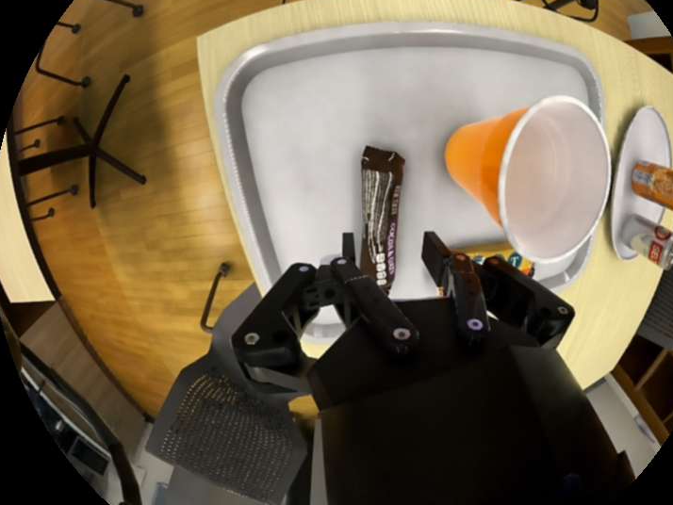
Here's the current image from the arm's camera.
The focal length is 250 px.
In the tool frame, the up-or-down offset from the tool line to the dark wrapped snack bar at [383, 212] is 0.011 m up.
To line up with the orange plastic cup at [527, 186], the gripper must shift right.
To reach the orange soda can at [642, 187], the hand has to go right.
Depth-wise, along the approach, the surface at [522, 141] lies in front of the fingers by 0.018 m.
From the end effector fingertips to the surface at [564, 69] it is 0.276 m.
